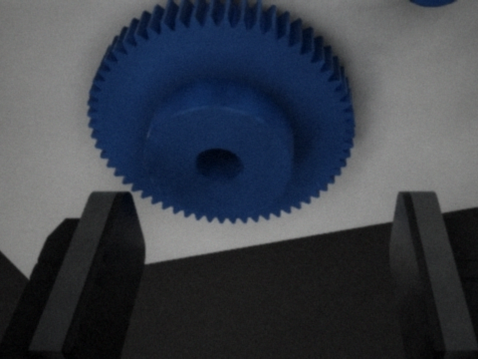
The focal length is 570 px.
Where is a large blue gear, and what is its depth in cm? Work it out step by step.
Pixel: (166, 92)
Edges: (87, 112), (353, 112)
Span in pixels = 353 - 87 = 266 px
True span: about 6.1 cm
Depth = focal length * true span / span in pixels = 570 * 6.1 / 266 = 13.1 cm
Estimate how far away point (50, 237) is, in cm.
10.8
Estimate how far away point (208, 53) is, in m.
0.12
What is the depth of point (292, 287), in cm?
20.7
